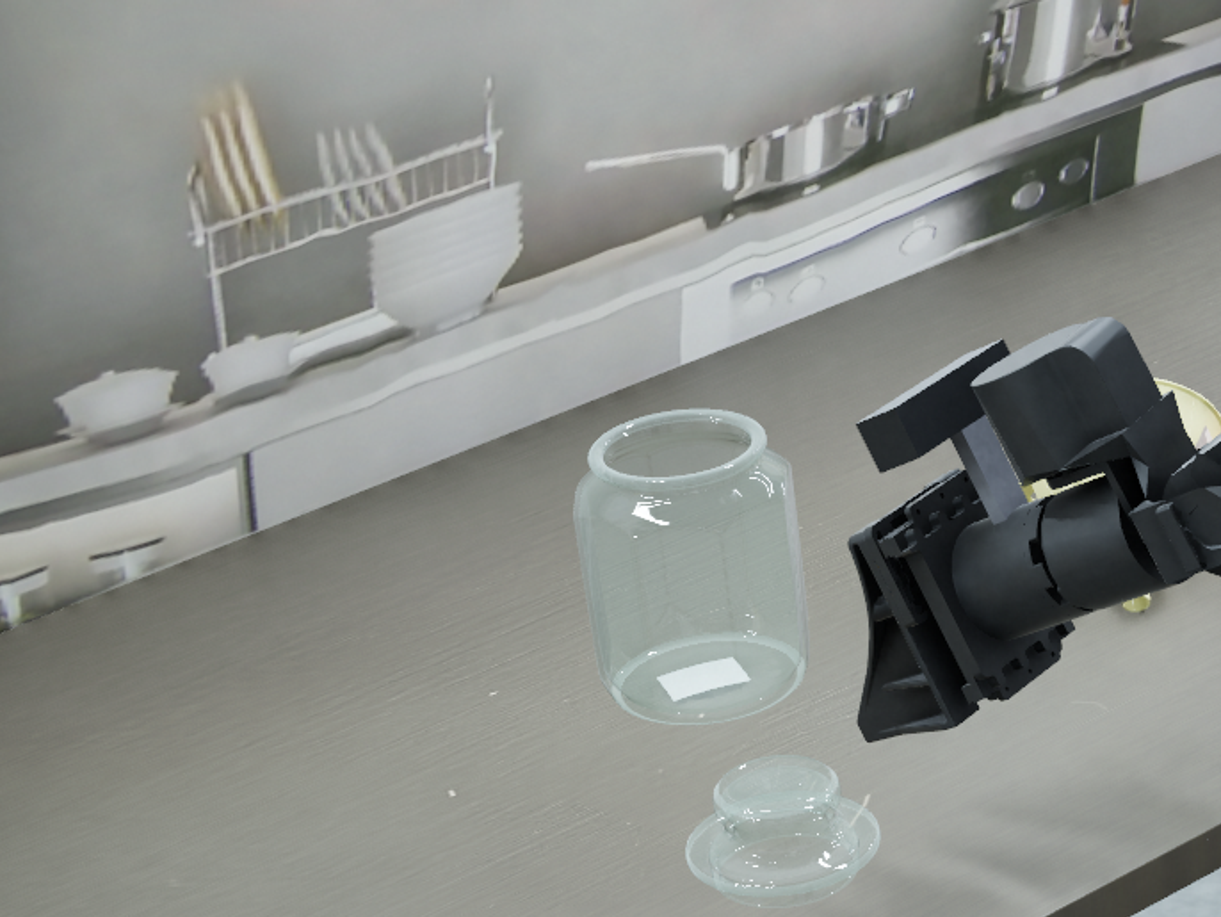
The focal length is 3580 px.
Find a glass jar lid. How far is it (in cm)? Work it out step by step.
Position in the image: (792, 827)
Edges: (713, 789), (850, 881)
Span in pixels = √((850 - 713)² + (881 - 789)²) = 165 px
Real span ≈ 8.0 cm
Distance = focal length × real span / span in pixels = 3580 × 8.0 / 165 = 173.6 cm
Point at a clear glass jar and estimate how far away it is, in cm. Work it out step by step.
Position in the image: (714, 533)
Edges: (672, 411), (709, 724)
Span in pixels = √((709 - 672)² + (724 - 411)²) = 315 px
Real span ≈ 17.0 cm
Distance = focal length × real span / span in pixels = 3580 × 17.0 / 315 = 193.2 cm
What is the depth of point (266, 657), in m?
2.02
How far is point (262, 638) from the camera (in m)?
2.05
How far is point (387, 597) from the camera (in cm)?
207.9
